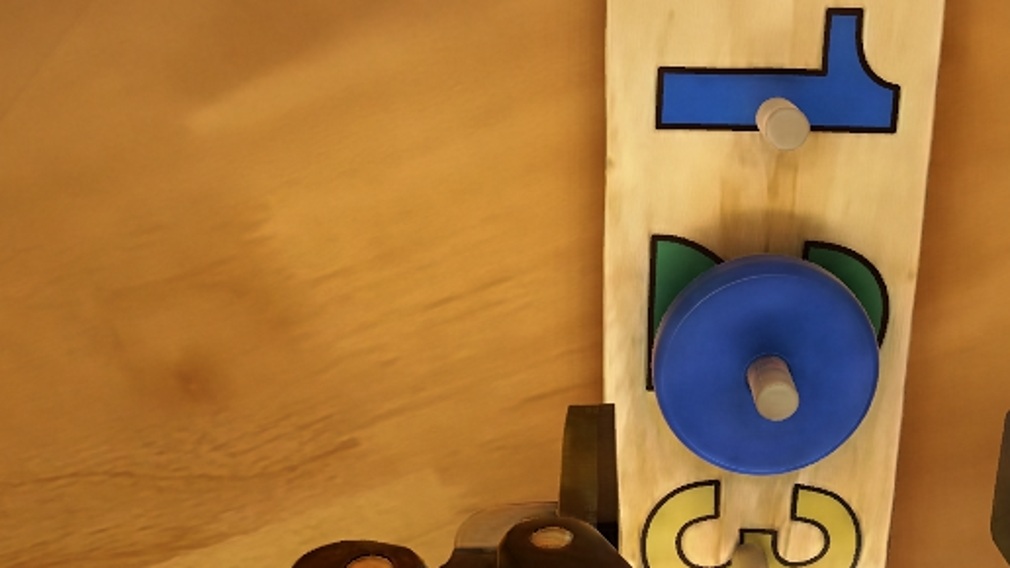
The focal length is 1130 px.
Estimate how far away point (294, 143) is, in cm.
19.6
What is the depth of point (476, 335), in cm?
20.9
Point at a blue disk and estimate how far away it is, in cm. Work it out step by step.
Pixel: (693, 351)
Edges: (651, 365), (878, 365)
Apparent size = 878 - 651 = 227 px
Actual size ≈ 3.8 cm
Distance from the camera = focal length × actual size / apparent size = 1130 × 3.8 / 227 = 18.9 cm
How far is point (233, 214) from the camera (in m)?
0.200
